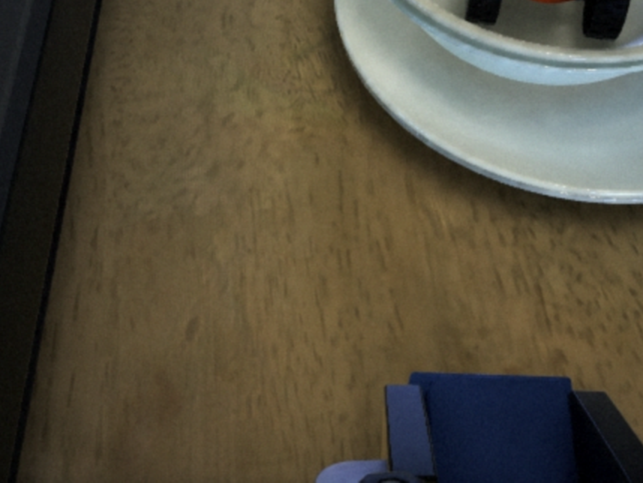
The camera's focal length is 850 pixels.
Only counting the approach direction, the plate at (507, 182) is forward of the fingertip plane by 9.9 cm.
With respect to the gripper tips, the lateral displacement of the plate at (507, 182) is 2.0 cm right.
